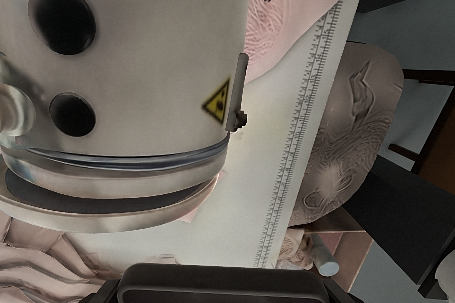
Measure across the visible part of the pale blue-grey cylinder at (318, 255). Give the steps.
Real size ≈ 6.2 cm
Edges: (312, 260), (328, 249)
Size in the image = √((328 - 312)² + (260 - 249)²) = 19 px
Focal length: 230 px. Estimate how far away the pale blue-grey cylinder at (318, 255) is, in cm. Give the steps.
Depth = focal length · real size / size in the image = 230 · 6.2 / 19 = 75.1 cm
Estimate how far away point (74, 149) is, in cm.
8.4
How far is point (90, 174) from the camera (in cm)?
8.9
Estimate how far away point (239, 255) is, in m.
0.43
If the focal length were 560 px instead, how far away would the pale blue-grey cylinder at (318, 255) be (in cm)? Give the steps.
Depth = focal length · real size / size in the image = 560 · 6.2 / 19 = 182.7 cm
